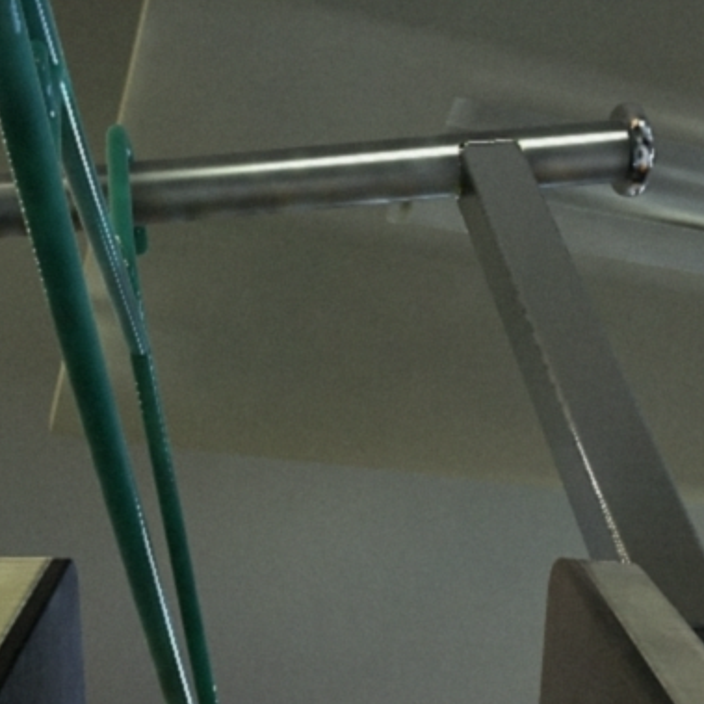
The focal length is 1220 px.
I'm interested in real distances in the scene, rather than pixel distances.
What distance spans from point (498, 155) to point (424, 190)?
3.2 cm

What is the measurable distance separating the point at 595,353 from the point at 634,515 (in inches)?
2.71

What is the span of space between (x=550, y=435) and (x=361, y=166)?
5.70 inches

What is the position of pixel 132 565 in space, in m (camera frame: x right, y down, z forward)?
(-0.056, 0.055, 0.308)

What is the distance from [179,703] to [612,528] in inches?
5.47

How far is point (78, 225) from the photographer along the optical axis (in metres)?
0.48

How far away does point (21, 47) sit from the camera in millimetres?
206

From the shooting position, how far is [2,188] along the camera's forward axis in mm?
470

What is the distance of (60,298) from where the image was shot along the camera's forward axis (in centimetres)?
24.2

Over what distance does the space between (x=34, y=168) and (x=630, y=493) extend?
0.21m

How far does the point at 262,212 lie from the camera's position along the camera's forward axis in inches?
19.38

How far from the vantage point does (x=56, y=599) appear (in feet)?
0.29

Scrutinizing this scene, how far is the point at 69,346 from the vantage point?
25.2 centimetres

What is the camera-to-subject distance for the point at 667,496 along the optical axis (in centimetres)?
36.3

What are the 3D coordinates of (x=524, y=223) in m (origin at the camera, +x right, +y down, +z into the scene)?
(0.063, -0.047, 0.458)

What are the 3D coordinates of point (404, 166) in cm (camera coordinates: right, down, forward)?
(2.0, -7.3, 49.1)

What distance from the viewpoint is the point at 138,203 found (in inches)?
18.79
